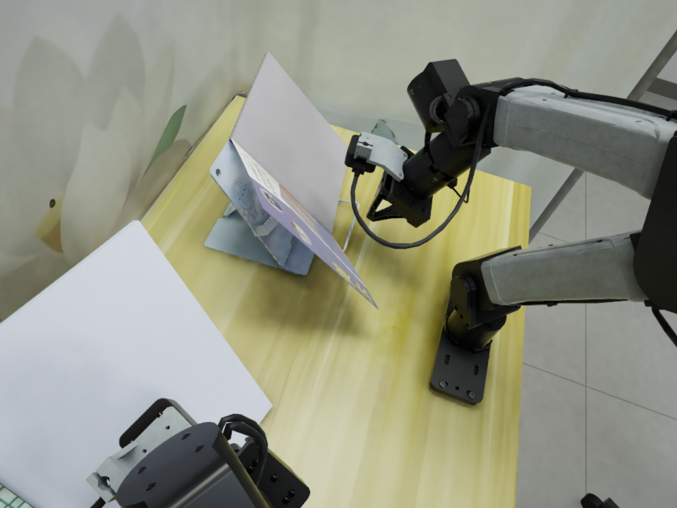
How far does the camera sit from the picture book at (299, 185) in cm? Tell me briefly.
Along the camera's viewing axis, the picture book at (299, 185) is 71.5 centimetres out.

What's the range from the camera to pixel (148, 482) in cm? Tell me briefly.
The z-distance from the camera to pixel (148, 482) is 23.1 centimetres.

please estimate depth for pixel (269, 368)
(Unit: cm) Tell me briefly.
The distance between the lens and pixel (269, 368) is 61.5 centimetres.

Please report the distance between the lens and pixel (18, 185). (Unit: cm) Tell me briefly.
Relative to the camera, pixel (18, 185) sits at a depth of 45.5 centimetres.

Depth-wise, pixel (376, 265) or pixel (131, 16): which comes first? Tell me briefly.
Comparing pixel (376, 265) and pixel (131, 16), the smaller distance from the camera belongs to pixel (131, 16).

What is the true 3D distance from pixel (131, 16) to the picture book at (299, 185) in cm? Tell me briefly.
The distance from pixel (131, 16) to the picture book at (299, 185) is 30.0 centimetres.

